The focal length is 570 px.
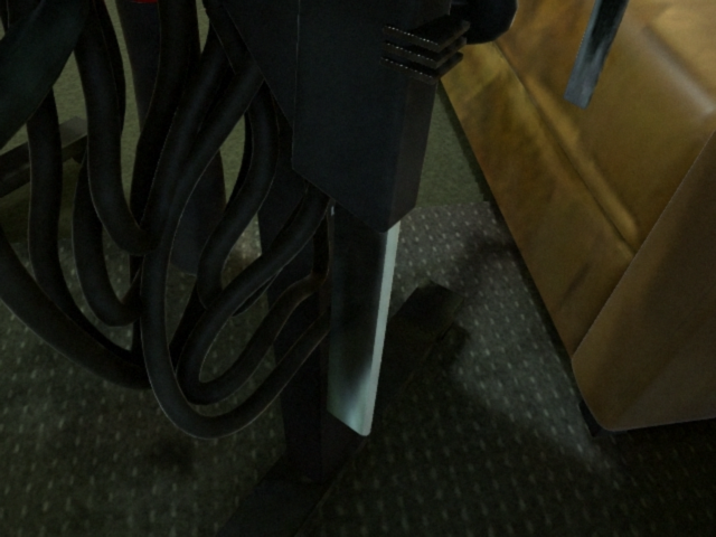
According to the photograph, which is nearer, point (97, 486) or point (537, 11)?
point (97, 486)

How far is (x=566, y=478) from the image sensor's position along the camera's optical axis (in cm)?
72.7

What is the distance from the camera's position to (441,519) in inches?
27.05

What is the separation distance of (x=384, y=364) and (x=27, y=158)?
75.1 cm

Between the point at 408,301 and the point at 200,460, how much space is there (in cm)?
35.3

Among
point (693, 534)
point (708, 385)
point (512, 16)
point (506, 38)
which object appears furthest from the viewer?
point (506, 38)

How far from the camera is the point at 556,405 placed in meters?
0.795

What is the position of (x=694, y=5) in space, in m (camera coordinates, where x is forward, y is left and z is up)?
(0.615, -0.364, 0.285)

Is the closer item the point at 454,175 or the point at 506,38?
the point at 506,38

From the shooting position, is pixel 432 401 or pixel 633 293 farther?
pixel 432 401

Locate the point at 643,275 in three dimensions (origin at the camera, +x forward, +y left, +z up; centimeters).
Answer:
(57.9, -29.2, -0.7)

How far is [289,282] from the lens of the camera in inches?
15.55

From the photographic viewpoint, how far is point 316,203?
15.7 centimetres

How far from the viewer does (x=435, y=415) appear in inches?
30.60

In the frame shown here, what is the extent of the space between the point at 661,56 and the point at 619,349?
0.308 metres

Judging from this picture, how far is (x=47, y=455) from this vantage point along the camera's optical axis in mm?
719

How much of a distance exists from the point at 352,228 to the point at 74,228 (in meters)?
0.070

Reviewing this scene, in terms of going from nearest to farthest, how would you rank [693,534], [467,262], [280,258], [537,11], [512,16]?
[512,16], [280,258], [693,534], [537,11], [467,262]

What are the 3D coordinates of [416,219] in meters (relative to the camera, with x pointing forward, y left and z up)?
(1.032, -0.107, 0.088)

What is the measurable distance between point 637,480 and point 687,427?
0.120m

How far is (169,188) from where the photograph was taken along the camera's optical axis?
0.150 meters

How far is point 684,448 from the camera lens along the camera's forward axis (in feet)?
2.495

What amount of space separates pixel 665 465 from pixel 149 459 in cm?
66.8
